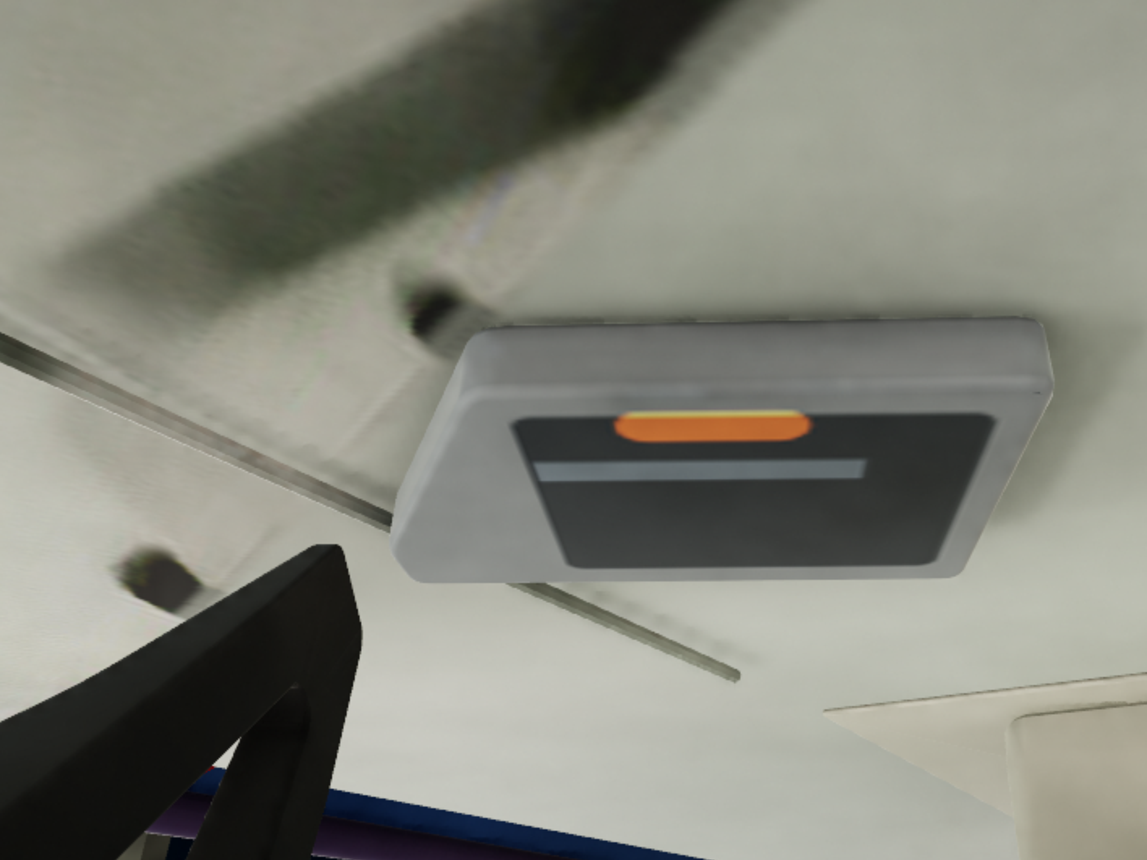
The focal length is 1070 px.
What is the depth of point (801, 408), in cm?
12.9
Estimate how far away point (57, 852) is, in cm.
6.9
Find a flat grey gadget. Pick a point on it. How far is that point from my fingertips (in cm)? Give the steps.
Where the fingertips would meet: at (758, 583), depth ~ 11.7 cm
Flat grey gadget: at (605, 501), depth ~ 15.2 cm
Ahead = object depth - fingertip depth = 15.2 - 11.7 = 3.5 cm
Right of the fingertips ~ -2.1 cm
Down from the fingertips ~ -0.3 cm
Straight-line distance = sqrt(ahead**2 + right**2 + down**2) = sqrt(3.5**2 + (-2.1)**2 + (-0.3)**2) = 4.1 cm
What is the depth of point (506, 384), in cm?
12.6
